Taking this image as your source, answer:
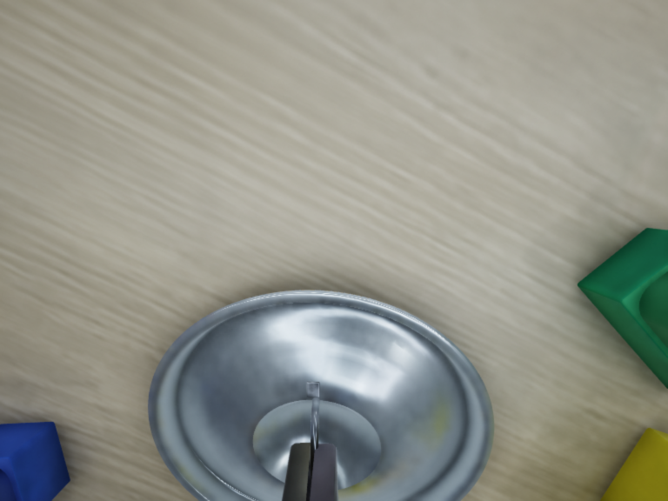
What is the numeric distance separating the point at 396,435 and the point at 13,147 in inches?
6.69

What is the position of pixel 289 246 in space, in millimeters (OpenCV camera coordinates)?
(-17, -1, 113)

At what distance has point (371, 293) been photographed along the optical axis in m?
0.115

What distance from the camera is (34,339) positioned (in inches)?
4.83

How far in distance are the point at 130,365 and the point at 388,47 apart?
0.156 metres

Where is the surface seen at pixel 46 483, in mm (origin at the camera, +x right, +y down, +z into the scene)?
(-120, 97, 125)

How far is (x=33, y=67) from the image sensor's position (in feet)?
0.339

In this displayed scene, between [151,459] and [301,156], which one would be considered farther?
[151,459]

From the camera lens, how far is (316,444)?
90 mm

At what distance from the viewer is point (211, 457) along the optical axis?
0.393ft

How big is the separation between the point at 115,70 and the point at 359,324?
0.119m

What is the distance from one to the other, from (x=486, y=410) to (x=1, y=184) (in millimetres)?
189

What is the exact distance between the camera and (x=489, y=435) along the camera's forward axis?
10.0cm

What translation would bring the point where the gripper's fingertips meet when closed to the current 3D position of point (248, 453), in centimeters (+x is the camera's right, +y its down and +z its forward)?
(-2.4, 0.2, 1.1)

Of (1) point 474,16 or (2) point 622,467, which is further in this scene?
(2) point 622,467

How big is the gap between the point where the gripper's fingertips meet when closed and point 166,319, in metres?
0.078

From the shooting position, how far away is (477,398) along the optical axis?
0.096 meters

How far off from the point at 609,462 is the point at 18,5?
11.08 inches

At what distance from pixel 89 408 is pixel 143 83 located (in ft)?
0.437

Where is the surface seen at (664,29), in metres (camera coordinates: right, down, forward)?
(0.106, -0.071, 0.096)

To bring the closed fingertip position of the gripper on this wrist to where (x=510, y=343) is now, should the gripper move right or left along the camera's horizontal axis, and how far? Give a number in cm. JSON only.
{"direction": "right", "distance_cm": 7.5}

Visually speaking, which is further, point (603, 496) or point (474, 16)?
point (603, 496)

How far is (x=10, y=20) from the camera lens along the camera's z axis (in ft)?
0.330

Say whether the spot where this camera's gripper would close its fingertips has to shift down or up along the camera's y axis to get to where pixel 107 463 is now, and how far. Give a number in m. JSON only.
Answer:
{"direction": "down", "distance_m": 0.024}

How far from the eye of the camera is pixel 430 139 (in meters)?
0.104
